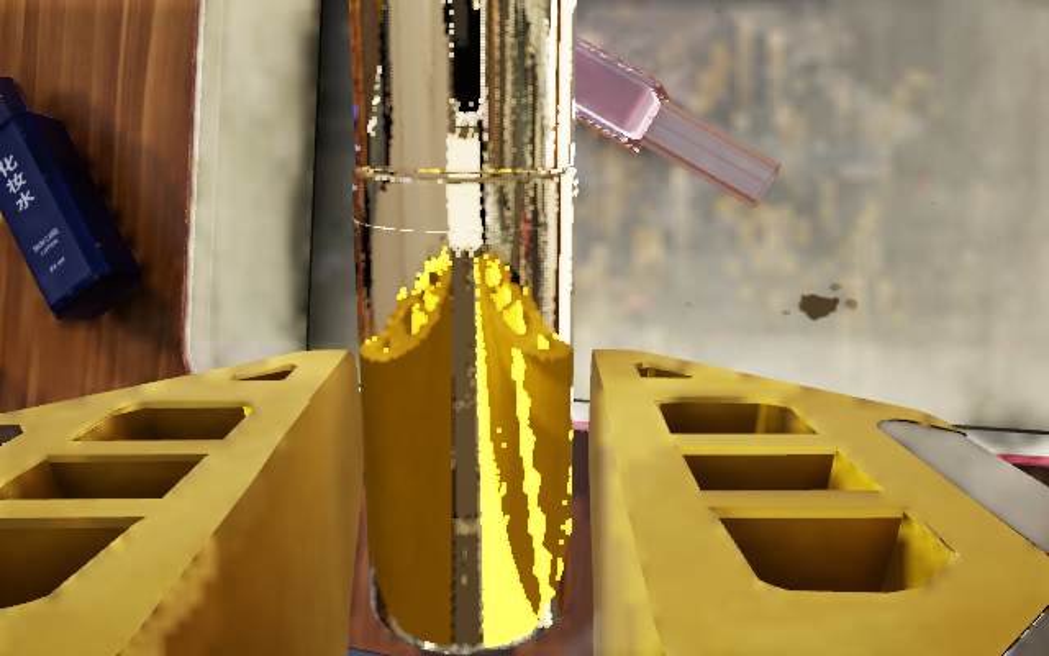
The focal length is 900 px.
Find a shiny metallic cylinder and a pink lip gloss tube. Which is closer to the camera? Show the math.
Shiny metallic cylinder: at (435, 440), depth ≈ 8.1 cm
Pink lip gloss tube: at (623, 110), depth ≈ 23.5 cm
Comparison: 8.1 < 23.5
Answer: shiny metallic cylinder
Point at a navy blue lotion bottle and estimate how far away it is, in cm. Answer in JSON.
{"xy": [81, 240], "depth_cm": 28.9}
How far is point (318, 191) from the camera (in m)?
0.284
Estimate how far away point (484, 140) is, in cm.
7.5
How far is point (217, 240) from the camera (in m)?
0.242
